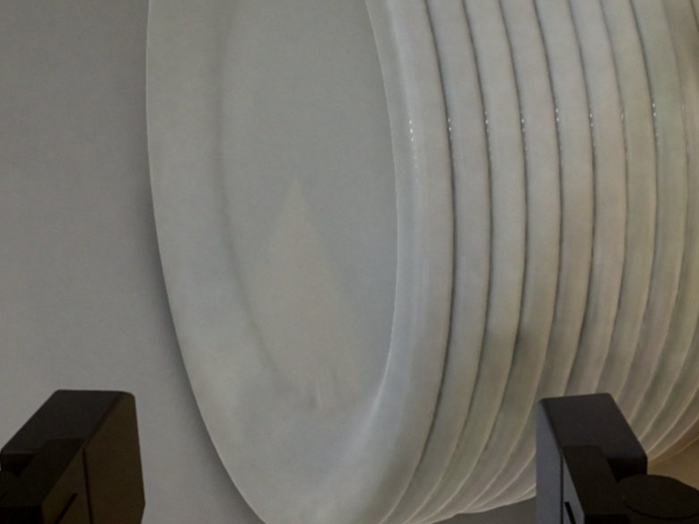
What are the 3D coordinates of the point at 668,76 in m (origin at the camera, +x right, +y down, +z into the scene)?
(0.069, -0.040, 0.228)

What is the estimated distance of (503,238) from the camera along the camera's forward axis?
0.214 m

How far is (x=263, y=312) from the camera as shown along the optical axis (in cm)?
33.7

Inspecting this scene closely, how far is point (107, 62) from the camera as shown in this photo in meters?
0.435

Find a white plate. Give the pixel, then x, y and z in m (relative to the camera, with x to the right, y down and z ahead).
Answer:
(297,212), at (-0.015, -0.014, 0.302)

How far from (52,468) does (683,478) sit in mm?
257

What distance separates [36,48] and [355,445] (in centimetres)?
24.7

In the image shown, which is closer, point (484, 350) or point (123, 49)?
point (484, 350)

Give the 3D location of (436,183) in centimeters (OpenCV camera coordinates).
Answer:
(1.7, -1.5, 20.5)

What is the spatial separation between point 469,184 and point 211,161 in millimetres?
170

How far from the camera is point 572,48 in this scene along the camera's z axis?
219 millimetres

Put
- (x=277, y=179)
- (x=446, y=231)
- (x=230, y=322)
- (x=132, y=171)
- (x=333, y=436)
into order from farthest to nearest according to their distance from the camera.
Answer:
1. (x=132, y=171)
2. (x=230, y=322)
3. (x=277, y=179)
4. (x=333, y=436)
5. (x=446, y=231)

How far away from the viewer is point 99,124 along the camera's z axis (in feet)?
1.371

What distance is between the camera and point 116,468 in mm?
115

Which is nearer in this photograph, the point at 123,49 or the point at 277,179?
the point at 277,179

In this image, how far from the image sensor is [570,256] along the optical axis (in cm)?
22.2

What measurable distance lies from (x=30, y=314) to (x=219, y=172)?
0.264ft

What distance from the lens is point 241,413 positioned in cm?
33.6
